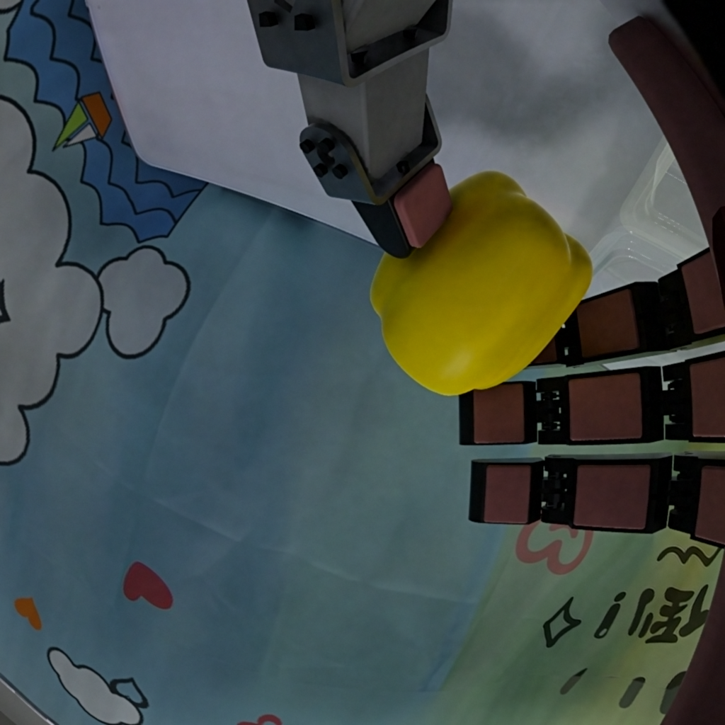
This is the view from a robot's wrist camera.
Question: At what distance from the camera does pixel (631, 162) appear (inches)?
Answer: Around 6.6 inches

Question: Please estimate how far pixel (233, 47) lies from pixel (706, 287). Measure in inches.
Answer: Around 13.0 inches

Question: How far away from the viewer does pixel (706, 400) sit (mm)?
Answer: Around 73 millimeters

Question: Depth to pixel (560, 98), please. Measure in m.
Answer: Around 0.157 meters

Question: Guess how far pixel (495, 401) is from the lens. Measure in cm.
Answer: Around 13.5 centimeters

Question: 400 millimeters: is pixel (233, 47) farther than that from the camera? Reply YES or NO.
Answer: NO

